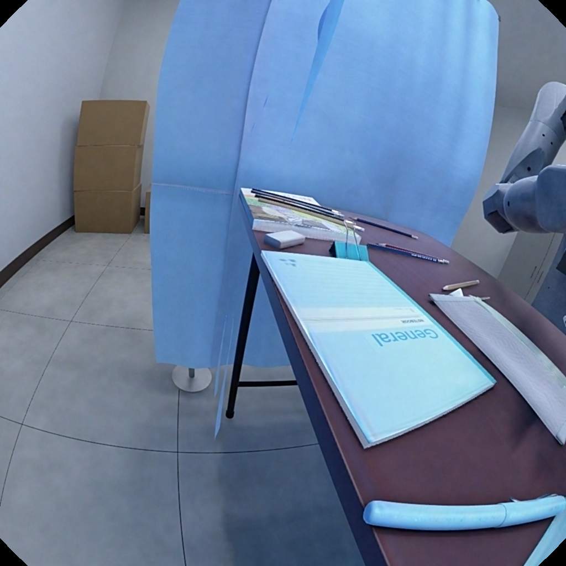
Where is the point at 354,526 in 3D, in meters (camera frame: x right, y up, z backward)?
(0.031, -0.104, -0.075)

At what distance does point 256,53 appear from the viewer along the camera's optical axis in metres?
0.42

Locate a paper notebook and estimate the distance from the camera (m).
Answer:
[349,337], 0.170 m

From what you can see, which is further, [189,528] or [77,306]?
[77,306]

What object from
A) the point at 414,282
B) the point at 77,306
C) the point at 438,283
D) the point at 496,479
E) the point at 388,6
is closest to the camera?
the point at 496,479

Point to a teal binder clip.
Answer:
(359, 255)

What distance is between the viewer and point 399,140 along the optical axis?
571 millimetres

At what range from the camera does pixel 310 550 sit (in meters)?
0.46

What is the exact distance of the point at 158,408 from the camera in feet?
2.59

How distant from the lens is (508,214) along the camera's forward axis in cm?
36.1

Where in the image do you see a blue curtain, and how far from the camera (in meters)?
(226, 273), 0.650 meters

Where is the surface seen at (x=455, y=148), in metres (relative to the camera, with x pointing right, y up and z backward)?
(0.524, 0.407, -0.603)

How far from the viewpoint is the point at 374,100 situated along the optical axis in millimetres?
509

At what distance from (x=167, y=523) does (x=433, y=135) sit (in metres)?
1.31

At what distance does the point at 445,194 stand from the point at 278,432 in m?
0.97

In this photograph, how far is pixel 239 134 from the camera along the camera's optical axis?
49.7 centimetres

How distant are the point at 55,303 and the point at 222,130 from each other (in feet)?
4.29

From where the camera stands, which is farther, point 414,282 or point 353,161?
point 353,161

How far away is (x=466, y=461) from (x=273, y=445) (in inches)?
32.96

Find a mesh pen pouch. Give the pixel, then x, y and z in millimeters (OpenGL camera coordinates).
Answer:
(540,394), at (233, -101, -140)

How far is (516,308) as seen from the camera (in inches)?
13.72
